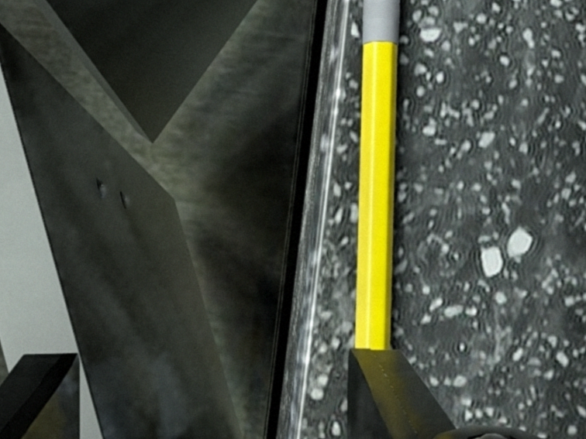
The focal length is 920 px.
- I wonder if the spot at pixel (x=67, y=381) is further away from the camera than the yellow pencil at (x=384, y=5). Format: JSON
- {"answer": false}
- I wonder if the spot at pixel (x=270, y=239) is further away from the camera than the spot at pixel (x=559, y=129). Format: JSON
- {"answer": true}
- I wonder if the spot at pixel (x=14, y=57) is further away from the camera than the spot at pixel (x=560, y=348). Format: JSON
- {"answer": true}
